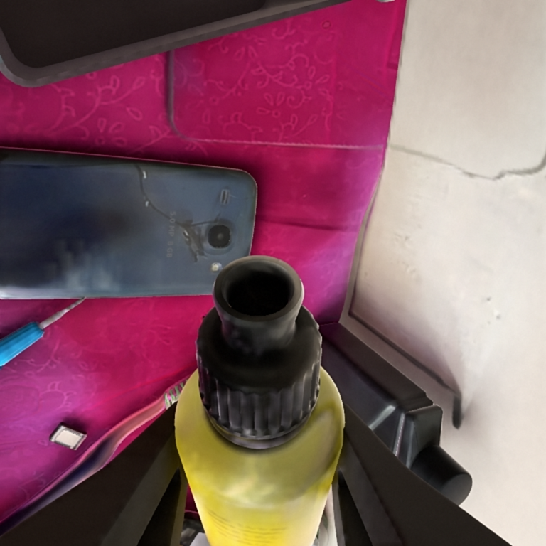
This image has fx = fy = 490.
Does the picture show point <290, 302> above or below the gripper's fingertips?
above
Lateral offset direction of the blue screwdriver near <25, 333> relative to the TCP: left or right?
left
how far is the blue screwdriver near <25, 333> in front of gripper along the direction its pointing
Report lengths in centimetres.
9.7
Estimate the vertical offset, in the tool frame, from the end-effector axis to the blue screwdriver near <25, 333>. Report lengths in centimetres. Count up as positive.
-3.7
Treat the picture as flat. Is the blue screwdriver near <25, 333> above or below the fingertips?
above
